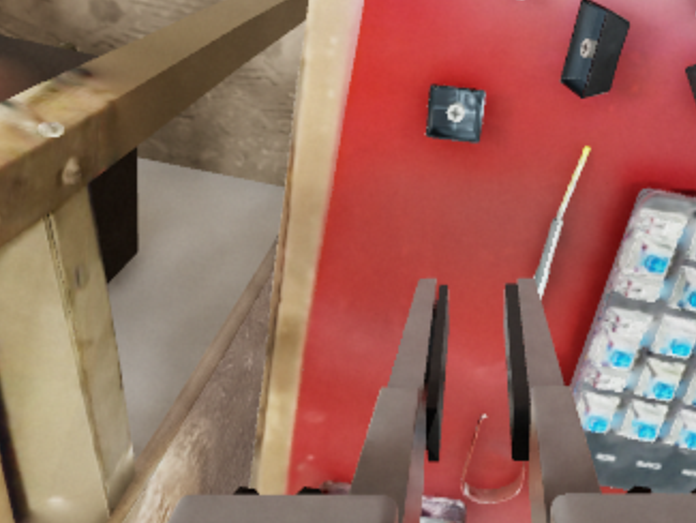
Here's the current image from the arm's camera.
For my depth test, please say which of pixel (273,374) and the precision screwdriver at pixel (555,223) is the farther object.
(1) pixel (273,374) (2) the precision screwdriver at pixel (555,223)
1

Please report the distance between the lens and pixel (630,110).
(1) 13 centimetres (2) 21 centimetres
2

Where along the depth axis is pixel (467,97), counting from the camera?
(1) 63 centimetres (2) 22 centimetres (3) 37 centimetres
2

How far back from the lens is pixel (652,258)?
(1) 21 centimetres (2) 40 centimetres
1

Range to pixel (607,103)?
(1) 5 centimetres (2) 21 centimetres (3) 11 centimetres
2

